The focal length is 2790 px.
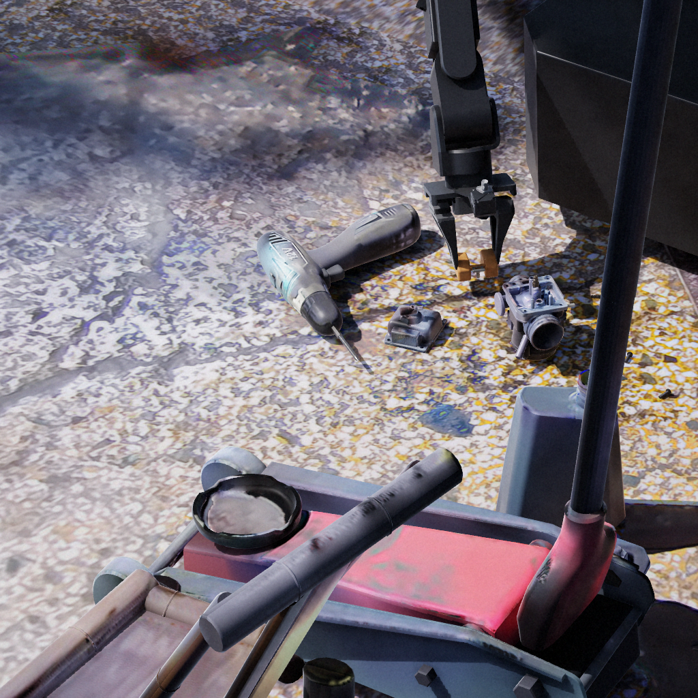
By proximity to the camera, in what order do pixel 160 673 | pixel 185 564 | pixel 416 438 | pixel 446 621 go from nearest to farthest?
pixel 160 673, pixel 446 621, pixel 185 564, pixel 416 438

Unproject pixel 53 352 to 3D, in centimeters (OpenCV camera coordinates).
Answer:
(-34.9, 0.4, 329.5)

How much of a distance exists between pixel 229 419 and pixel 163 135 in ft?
2.045

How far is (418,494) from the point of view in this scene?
226.9 centimetres

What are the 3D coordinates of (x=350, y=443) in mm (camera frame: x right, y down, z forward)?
(1, 106, 3128)

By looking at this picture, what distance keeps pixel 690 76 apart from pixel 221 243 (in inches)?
24.65

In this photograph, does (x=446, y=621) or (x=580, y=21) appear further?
(x=580, y=21)

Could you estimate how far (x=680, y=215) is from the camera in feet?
10.824

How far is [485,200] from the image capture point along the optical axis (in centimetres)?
320.7

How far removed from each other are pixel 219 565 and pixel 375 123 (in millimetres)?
988

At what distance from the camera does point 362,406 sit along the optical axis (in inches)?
125.26

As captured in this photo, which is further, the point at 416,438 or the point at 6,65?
the point at 6,65

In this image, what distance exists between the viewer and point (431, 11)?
3.281 meters

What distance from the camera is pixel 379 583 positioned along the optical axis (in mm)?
2746

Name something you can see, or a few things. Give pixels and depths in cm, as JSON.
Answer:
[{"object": "cordless drill", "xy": [317, 270], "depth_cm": 333.0}, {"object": "grey float bowl cover", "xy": [416, 330], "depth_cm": 326.1}, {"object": "grey carburetor", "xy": [547, 310], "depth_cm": 318.2}, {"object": "orange float", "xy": [487, 262], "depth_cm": 333.1}, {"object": "brown chair", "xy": [162, 633], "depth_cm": 256.1}]

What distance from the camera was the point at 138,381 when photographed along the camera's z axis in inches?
127.62

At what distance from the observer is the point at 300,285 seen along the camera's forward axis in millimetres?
3305

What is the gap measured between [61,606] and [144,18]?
48.63 inches
